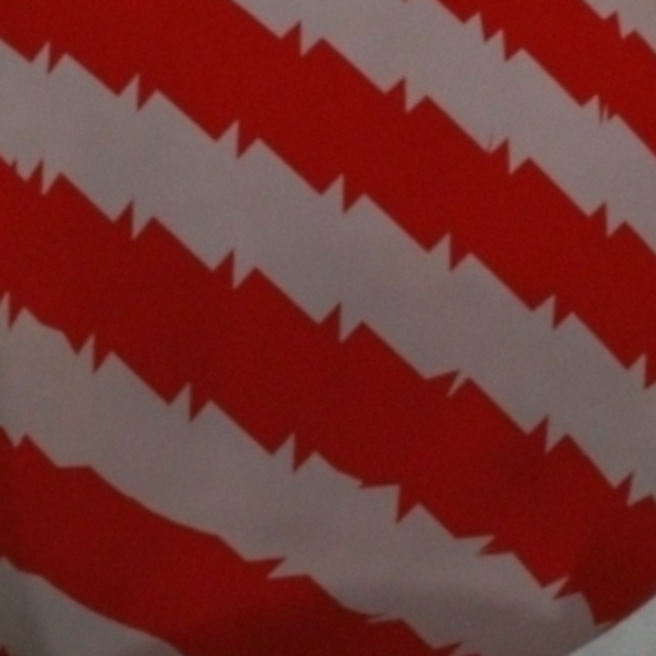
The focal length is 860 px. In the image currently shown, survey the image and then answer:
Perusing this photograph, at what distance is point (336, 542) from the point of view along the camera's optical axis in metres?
0.055

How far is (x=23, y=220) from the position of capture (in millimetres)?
59

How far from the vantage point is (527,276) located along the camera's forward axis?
54 millimetres

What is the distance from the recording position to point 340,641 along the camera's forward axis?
0.059m

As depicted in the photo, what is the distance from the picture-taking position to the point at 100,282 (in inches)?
2.22

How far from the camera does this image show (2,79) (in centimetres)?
6.2

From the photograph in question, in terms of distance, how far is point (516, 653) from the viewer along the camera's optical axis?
0.206 ft

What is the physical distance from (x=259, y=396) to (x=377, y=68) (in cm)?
2.2

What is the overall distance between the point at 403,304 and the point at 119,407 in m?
0.020

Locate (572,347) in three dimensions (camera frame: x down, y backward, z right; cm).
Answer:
(0.1, -5.4, 1.5)

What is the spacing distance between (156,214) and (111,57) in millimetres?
12

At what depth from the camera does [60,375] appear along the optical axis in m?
0.058

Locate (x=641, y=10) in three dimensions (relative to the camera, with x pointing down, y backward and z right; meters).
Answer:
(-0.023, -0.064, 0.023)

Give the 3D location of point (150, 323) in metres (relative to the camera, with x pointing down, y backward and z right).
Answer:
(0.000, -0.055, -0.011)

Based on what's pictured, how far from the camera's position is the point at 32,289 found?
0.193 ft

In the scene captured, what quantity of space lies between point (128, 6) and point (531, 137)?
28 millimetres
